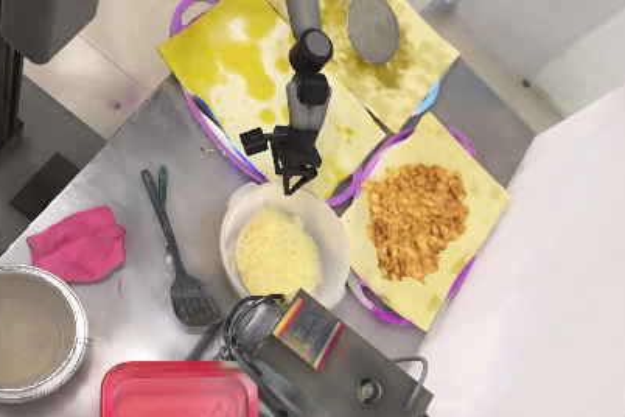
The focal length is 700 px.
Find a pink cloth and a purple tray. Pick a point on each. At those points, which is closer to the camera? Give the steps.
Pink cloth: pixel (98, 240), depth ~ 130.9 cm
Purple tray: pixel (246, 165), depth ~ 147.2 cm
Comparison: 130.9 < 147.2
Closer: pink cloth
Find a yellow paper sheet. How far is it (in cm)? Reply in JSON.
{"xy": [426, 307], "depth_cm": 159.3}
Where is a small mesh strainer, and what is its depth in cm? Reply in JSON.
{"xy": [378, 41], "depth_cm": 164.9}
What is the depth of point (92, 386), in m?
1.271
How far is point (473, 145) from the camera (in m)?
1.791
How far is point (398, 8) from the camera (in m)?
1.742
